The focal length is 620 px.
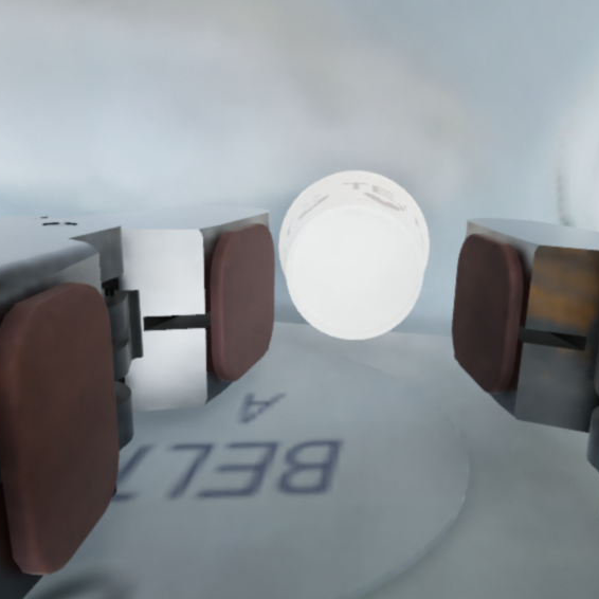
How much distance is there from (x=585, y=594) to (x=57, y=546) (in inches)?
2.83

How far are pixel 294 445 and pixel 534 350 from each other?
0.163 ft

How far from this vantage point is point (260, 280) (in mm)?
134

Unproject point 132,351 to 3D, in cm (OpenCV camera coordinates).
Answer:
(-2.9, 1.0, 11.1)

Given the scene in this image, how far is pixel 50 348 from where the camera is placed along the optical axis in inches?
2.55

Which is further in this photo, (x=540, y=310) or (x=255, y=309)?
(x=255, y=309)

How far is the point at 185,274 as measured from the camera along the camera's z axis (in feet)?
0.365

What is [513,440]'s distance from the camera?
5.29 inches

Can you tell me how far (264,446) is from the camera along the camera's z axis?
0.399ft

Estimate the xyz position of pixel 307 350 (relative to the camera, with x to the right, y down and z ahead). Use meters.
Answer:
(0.003, 0.015, 0.182)

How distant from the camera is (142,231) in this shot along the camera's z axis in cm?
10.8

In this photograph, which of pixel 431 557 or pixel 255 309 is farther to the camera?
pixel 255 309

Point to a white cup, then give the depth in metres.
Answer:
(367, 277), 0.162 metres

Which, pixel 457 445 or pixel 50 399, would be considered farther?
pixel 457 445

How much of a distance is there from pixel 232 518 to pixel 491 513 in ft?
0.148

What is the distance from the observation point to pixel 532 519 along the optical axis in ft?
0.341

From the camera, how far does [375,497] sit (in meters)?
0.105
